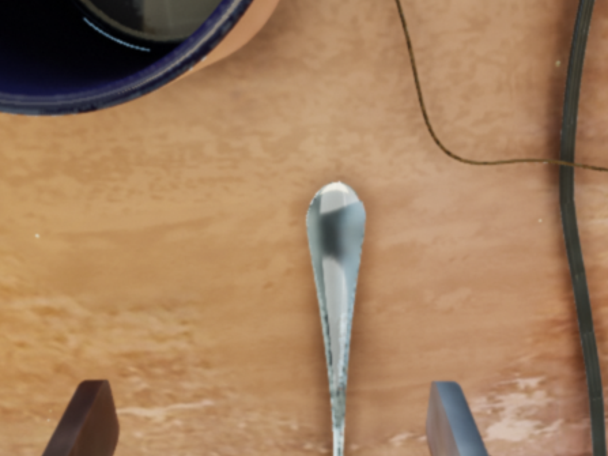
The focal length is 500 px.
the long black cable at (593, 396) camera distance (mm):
213
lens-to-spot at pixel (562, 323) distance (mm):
210
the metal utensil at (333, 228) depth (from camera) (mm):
187
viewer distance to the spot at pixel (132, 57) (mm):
148
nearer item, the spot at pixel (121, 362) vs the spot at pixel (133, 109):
spot at pixel (133, 109)
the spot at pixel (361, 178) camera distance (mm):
184
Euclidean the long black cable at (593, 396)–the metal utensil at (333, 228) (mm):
133
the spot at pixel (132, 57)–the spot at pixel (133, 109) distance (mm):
28
